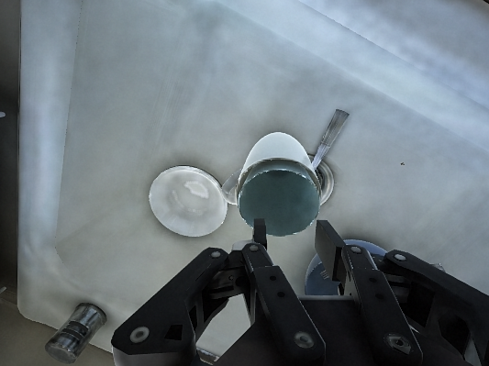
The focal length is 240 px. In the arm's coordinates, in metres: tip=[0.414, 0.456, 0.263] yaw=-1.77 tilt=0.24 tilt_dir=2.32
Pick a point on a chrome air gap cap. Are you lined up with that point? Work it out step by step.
Chrome air gap cap: at (65, 338)
Spot straight below the gripper: (288, 146)
Gap right in the image ≈ -0.249 m
Gap up in the image ≈ -0.195 m
Image right, in the arm's axes = (cos(yaw), sin(yaw)) = (cos(-1.77), sin(-1.77)) = (-0.198, -0.980)
Image up, in the arm's axes = (-sin(yaw), cos(yaw)) = (0.980, -0.198)
Move = gap right × image right + gap up × image up = -0.249 × (-0.198, -0.980) + (-0.195) × (0.980, -0.198) = (-0.142, 0.283) m
New position = tip + move = (0.414, 0.456) + (-0.142, 0.283) = (0.272, 0.739) m
Length of the move = √((-0.142)² + 0.283²) = 0.317 m
Lined up (within 0.02 m)? 0.317 ≥ 0.02, so no
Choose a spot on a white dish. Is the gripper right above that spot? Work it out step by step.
White dish: at (187, 188)
Spot straight below the gripper: (288, 146)
Gap right in the image ≈ -0.174 m
Gap up in the image ≈ -0.100 m
Image right, in the arm's axes = (cos(yaw), sin(yaw)) = (cos(-1.77), sin(-1.77)) = (-0.198, -0.980)
Image up, in the arm's axes = (-sin(yaw), cos(yaw)) = (0.980, -0.198)
Move = gap right × image right + gap up × image up = -0.174 × (-0.198, -0.980) + (-0.100) × (0.980, -0.198) = (-0.064, 0.190) m
New position = tip + move = (0.414, 0.456) + (-0.064, 0.190) = (0.350, 0.646) m
Length of the move = √((-0.064)² + 0.190²) = 0.200 m
Lined up (within 0.02 m)? 0.200 ≥ 0.02, so no
